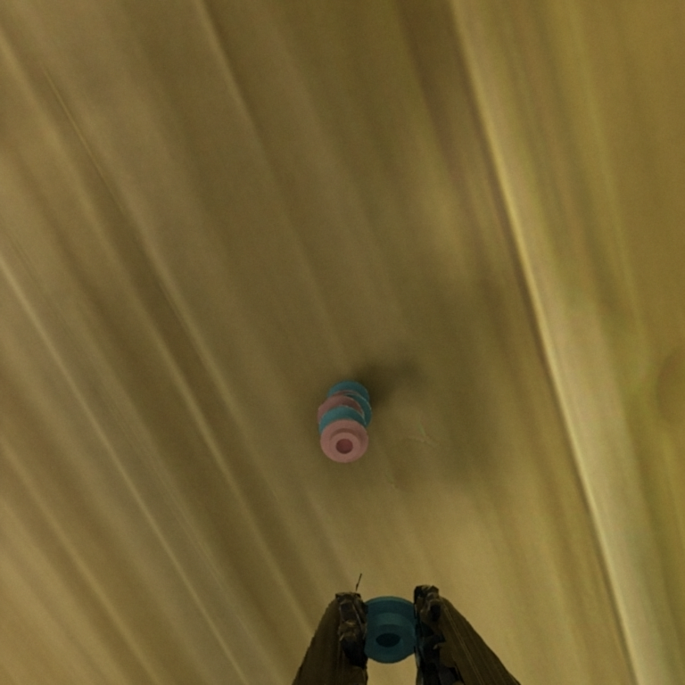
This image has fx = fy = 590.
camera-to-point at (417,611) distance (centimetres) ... 7.9
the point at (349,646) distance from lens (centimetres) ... 6.4
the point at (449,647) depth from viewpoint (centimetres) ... 6.7
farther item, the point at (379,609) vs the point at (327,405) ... point at (327,405)
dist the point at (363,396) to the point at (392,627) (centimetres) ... 8.1
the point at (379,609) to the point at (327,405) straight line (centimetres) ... 6.8
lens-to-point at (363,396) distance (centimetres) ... 15.9
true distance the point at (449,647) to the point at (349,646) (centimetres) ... 1.2
